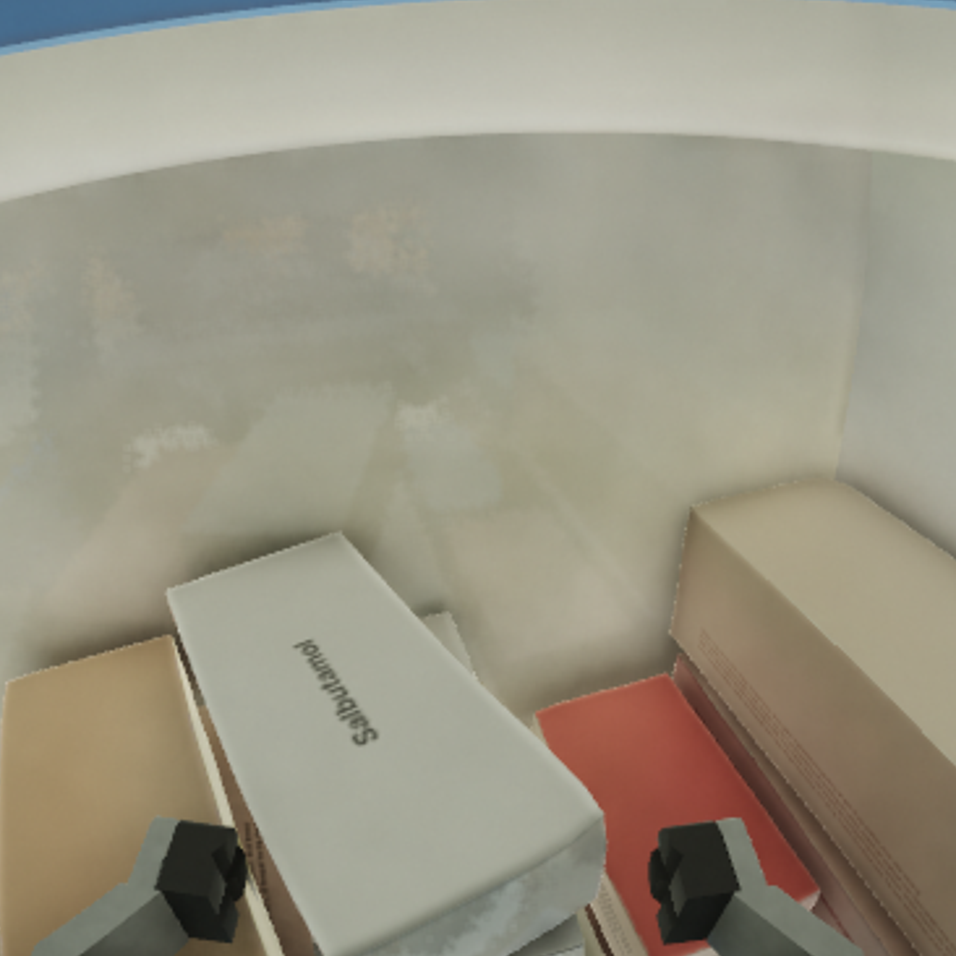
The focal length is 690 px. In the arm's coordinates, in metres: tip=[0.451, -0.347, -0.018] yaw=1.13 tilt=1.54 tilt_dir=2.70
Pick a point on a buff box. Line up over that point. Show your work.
Buff box: at (829, 662)
Spot straight below the gripper: (456, 919)
Error right in the image ≈ 0.104 m
Error up in the image ≈ 0.054 m
Image right, in the arm's axes = (cos(yaw), sin(yaw)) = (cos(1.13), sin(1.13)) = (0.427, 0.904)
Image up, in the arm's axes = (-sin(yaw), cos(yaw)) = (-0.904, 0.427)
Move = error right × image right + error up × image up = 0.104 × (0.427, 0.904) + 0.054 × (-0.904, 0.427) = (-0.004, 0.117) m
New position = tip + move = (0.451, -0.347) + (-0.004, 0.117) = (0.447, -0.230) m
Distance to move = √((-0.004)² + 0.117²) = 0.117 m
Lined up to begin with (within 0.02 m)? 0.117 ≥ 0.02, so no
